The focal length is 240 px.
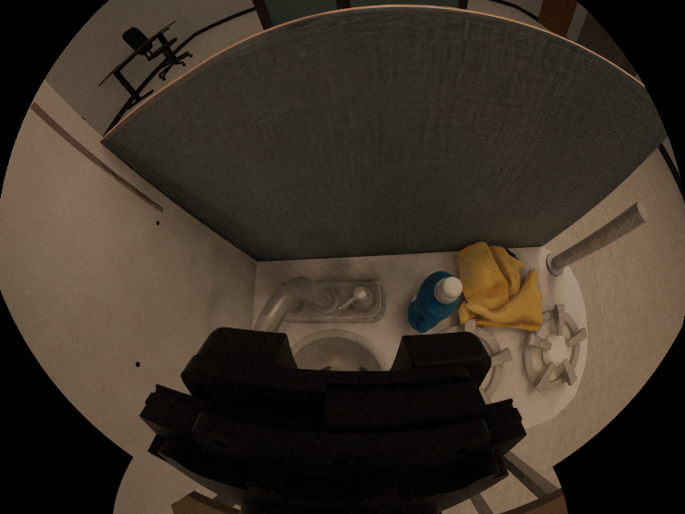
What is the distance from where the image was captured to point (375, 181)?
17.9cm

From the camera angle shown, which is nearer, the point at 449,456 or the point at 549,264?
the point at 449,456

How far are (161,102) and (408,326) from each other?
34.5 cm

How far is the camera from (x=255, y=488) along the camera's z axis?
0.03 metres

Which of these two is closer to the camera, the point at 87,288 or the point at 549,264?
the point at 87,288

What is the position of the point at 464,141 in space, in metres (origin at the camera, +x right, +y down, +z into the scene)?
(0.080, -0.076, 0.130)

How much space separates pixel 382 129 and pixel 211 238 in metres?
0.23

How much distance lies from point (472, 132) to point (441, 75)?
0.05 metres

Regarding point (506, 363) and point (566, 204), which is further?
point (506, 363)

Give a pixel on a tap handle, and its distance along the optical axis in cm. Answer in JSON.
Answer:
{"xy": [359, 299], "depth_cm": 27.1}

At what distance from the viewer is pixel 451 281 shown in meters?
0.20

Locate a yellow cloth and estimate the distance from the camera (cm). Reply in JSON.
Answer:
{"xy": [485, 278], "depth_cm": 27.8}

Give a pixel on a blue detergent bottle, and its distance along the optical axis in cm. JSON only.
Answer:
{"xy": [429, 309], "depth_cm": 22.1}

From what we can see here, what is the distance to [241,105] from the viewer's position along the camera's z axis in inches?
4.14

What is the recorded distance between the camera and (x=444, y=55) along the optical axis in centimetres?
7.6

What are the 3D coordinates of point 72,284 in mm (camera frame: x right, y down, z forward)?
(-177, 18, 83)

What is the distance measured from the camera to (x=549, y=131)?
0.10m

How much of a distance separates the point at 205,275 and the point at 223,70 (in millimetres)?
217

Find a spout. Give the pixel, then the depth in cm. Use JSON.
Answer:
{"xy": [298, 288], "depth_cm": 19.4}

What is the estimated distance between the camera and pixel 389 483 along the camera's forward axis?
0.086ft

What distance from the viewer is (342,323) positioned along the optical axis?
0.32 metres
